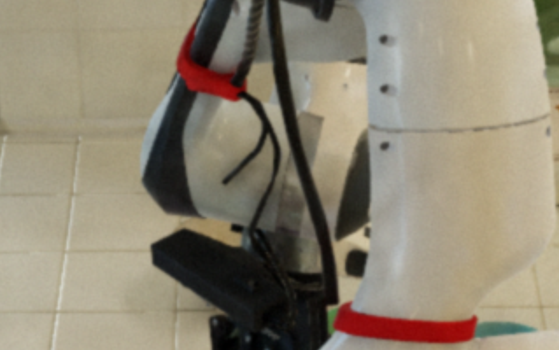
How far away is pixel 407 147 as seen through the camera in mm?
1484

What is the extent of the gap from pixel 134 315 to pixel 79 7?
1.320 feet

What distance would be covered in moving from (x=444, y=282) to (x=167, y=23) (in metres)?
1.132

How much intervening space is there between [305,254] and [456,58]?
22.15 inches

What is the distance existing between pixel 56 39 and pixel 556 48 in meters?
0.540

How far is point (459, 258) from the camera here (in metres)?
1.483

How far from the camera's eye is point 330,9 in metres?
1.533

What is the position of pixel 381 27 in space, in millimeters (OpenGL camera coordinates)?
(60, 88, -1492)

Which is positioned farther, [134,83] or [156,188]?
[134,83]

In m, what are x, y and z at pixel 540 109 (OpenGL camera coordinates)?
(0.155, 0.039, -1.496)

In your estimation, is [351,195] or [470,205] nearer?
[470,205]

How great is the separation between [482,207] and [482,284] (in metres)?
0.047

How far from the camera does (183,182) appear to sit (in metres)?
1.895

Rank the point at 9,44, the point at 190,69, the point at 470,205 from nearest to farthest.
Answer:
the point at 470,205 < the point at 190,69 < the point at 9,44

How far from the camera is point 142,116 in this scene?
103.43 inches

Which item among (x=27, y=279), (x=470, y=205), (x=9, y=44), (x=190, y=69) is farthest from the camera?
(x=9, y=44)

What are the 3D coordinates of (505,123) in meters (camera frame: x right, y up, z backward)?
(0.133, 0.030, -1.476)

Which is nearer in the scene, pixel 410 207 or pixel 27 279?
pixel 410 207

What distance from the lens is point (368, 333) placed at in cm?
150.1

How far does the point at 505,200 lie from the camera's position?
1.482 meters

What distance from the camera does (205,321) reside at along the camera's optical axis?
230.0cm

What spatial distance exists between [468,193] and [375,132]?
0.233 feet

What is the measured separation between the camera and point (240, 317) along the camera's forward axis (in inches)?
77.09
